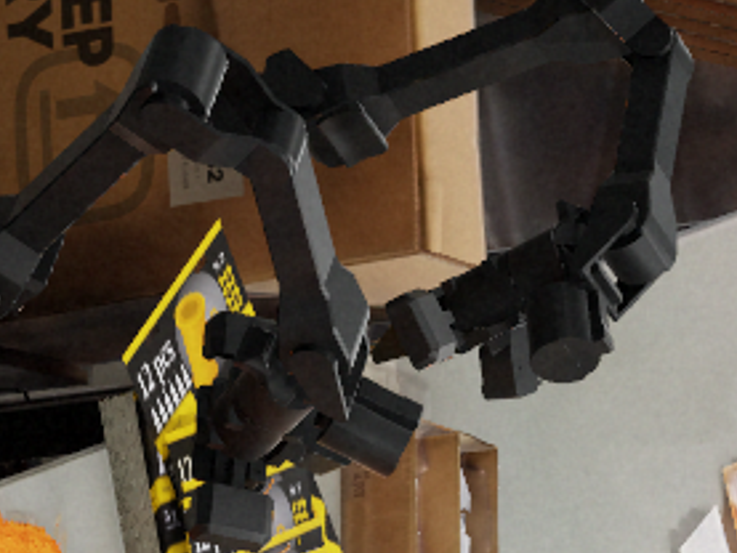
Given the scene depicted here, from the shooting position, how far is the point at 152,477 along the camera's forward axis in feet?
14.281

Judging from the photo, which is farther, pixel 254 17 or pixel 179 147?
pixel 254 17

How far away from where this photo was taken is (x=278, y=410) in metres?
3.992

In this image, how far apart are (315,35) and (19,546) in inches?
31.83

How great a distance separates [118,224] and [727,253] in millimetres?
1022

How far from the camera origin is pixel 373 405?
399.3 cm

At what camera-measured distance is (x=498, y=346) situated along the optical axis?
435.6 cm

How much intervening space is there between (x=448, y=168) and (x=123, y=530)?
2.750 feet

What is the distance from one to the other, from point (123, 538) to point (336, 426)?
0.427 metres

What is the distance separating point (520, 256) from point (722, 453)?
1.295 metres

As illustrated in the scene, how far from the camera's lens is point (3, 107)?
4937mm

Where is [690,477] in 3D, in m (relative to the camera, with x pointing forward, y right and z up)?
(5.505, 0.332, -0.207)

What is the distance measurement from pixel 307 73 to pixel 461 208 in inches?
23.72

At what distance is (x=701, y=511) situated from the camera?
18.109 ft

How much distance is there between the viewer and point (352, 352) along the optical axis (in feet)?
12.925

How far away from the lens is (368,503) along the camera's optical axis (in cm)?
473.3

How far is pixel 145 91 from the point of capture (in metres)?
3.787

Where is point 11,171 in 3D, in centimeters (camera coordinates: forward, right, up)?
(492.4, -32.8, 9.7)

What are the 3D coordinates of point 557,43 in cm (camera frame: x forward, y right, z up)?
(448.8, 15.9, 19.6)
